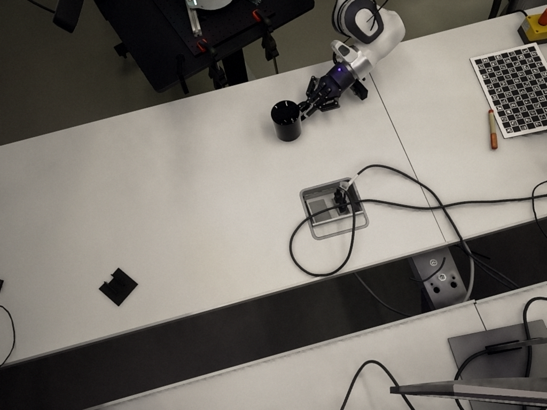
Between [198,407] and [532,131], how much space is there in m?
1.169

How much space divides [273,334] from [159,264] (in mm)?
795

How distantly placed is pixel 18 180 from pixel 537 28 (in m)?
1.669

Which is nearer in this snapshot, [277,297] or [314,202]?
[314,202]

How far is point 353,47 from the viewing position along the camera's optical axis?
3.352 feet

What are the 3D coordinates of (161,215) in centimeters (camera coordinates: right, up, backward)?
(-32.4, -3.2, -106.7)

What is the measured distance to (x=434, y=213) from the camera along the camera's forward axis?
1.013 metres

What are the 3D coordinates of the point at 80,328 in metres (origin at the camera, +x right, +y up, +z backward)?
(-0.503, -0.321, -0.967)

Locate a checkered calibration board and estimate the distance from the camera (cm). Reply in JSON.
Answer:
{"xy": [516, 107], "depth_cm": 110.2}

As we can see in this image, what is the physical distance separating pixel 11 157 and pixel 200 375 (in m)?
1.099

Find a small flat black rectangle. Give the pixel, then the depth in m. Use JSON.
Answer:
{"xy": [119, 290], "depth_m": 0.993}

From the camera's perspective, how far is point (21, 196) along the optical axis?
3.680 ft

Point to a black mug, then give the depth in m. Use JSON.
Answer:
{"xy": [286, 122], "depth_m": 1.038}

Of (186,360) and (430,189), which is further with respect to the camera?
(186,360)

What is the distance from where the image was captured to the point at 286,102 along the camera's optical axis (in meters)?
1.060

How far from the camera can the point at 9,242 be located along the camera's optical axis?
1069mm

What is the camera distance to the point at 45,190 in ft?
3.687

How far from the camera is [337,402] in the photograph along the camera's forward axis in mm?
863

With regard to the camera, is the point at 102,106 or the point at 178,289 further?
the point at 102,106

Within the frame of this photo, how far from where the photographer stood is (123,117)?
1.203 m
